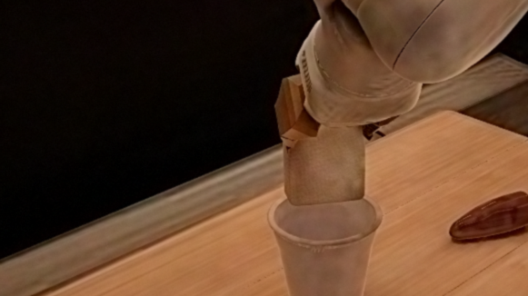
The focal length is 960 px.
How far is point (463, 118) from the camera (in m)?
1.377
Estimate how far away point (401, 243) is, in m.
1.068
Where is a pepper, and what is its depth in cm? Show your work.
Position in the image: (502, 217)
Edges: (487, 200), (498, 234)
Apparent span = sqrt((498 - 487)**2 + (234 - 200)**2) = 36 px
Actual span ~ 3.9 cm
Distance from the camera = focal length * actual span / apparent span = 960 * 3.9 / 36 = 104.0 cm
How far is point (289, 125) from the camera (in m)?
0.767
